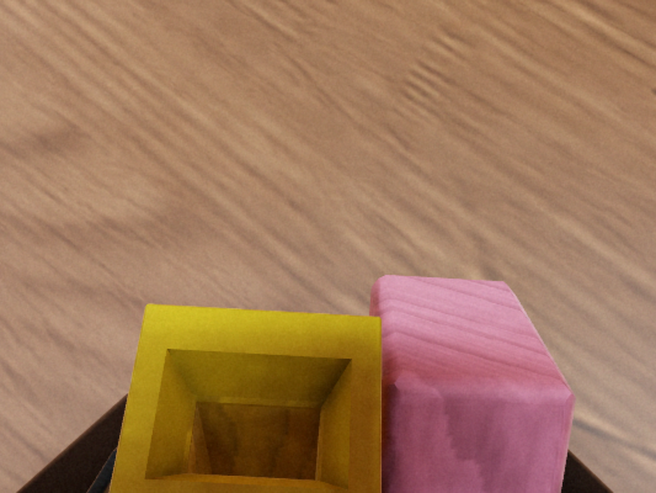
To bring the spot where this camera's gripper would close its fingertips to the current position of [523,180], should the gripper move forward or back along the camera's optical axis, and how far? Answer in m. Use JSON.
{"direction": "forward", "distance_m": 0.045}

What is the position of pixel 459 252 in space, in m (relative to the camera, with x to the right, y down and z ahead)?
(0.023, 0.001, 0.143)

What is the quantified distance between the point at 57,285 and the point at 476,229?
0.077m

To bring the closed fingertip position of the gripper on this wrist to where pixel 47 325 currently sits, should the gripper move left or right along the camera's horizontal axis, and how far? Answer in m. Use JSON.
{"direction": "left", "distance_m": 0.051}

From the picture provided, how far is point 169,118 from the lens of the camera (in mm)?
161

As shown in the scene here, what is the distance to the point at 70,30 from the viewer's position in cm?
17.1

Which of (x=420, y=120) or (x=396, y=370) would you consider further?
(x=420, y=120)

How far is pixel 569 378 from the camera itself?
134mm

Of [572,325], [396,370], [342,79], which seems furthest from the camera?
[342,79]

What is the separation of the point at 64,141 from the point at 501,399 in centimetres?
12.1

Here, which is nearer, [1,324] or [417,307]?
[417,307]

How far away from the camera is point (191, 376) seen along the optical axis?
0.063 meters

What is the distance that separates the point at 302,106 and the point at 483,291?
3.15 inches

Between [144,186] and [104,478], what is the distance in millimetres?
95

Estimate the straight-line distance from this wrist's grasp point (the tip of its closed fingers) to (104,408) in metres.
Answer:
0.058

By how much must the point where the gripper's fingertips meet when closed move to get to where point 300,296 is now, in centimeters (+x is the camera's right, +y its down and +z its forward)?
(-0.5, -1.4, 4.4)

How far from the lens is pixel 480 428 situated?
6.7cm

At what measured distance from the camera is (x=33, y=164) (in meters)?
0.162

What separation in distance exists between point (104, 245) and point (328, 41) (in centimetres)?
5.8

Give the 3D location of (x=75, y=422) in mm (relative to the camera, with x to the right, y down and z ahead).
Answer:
(-44, 31, 143)

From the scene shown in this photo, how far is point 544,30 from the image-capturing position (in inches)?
6.11

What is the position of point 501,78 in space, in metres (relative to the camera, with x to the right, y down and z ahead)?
(0.032, -0.031, 0.153)

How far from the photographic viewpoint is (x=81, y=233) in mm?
155

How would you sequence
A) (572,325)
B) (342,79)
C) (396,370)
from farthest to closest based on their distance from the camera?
(342,79) > (572,325) > (396,370)

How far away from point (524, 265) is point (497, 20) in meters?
0.049

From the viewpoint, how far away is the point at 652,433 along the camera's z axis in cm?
12.9

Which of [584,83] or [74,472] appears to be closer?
[74,472]
